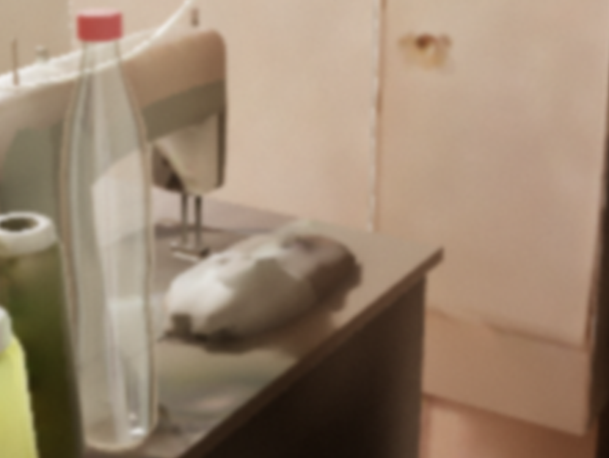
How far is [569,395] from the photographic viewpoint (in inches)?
72.70

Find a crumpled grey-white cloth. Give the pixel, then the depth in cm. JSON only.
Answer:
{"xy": [197, 299], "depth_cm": 105.6}

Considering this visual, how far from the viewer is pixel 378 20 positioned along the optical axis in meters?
1.797

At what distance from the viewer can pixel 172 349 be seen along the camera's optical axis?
101.2cm

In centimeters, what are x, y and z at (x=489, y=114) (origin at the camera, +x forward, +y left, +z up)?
(176.2, -27.0, 16.9)

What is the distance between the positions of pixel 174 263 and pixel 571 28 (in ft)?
2.492

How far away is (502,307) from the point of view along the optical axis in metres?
1.852

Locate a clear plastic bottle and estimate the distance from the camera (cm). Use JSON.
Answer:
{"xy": [119, 387], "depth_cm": 82.9}

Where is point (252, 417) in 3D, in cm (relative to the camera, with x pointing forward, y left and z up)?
(96.4, 4.3, -15.0)

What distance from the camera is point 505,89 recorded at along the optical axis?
5.702ft

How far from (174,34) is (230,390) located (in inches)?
13.46

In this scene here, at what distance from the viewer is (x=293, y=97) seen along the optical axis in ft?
6.269

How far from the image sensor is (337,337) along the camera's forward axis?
3.464 ft

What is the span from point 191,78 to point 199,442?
0.353 meters

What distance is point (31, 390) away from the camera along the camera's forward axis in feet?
2.497
